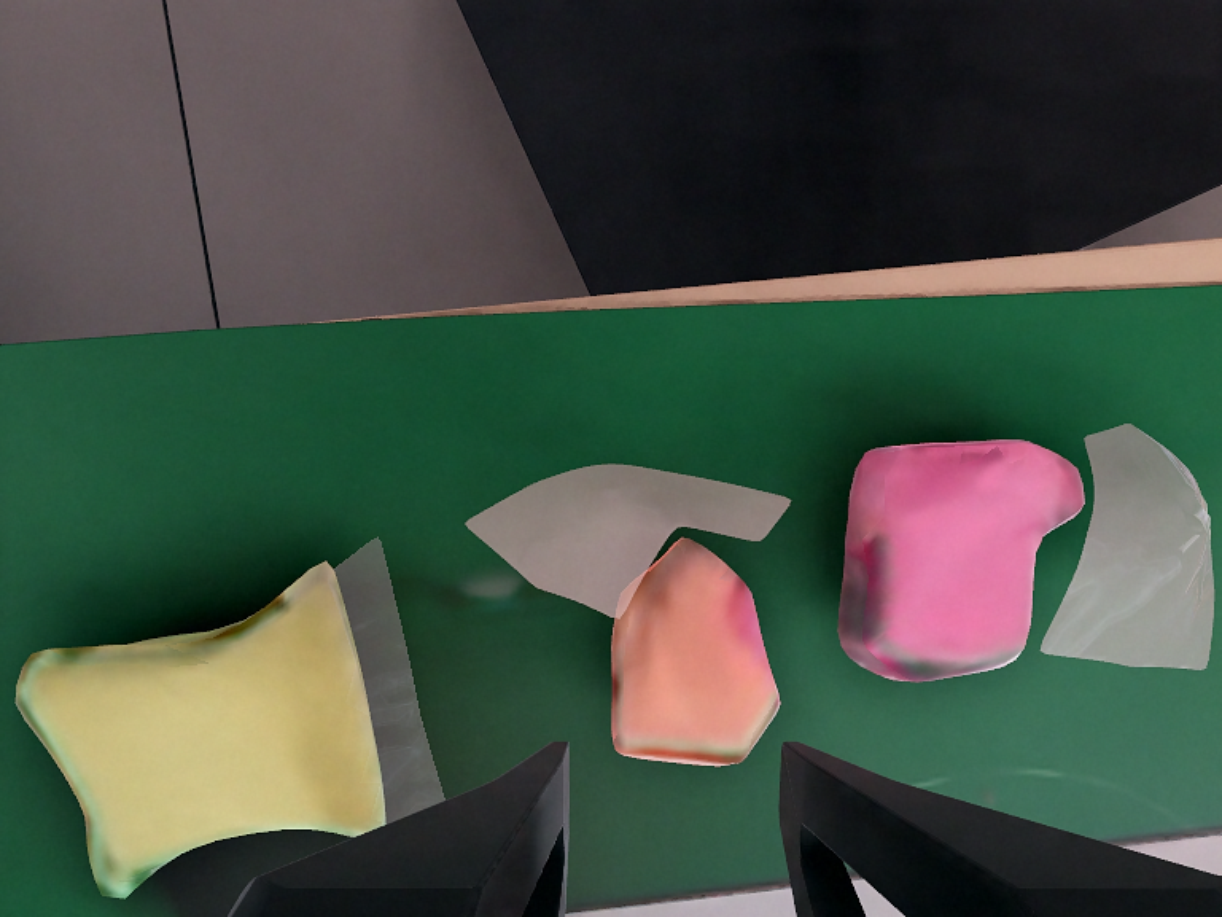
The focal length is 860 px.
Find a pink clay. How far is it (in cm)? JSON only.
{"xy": [968, 604], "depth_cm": 16.0}
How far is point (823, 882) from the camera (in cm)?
12.1
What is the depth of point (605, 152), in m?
0.64
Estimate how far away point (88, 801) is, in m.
0.17
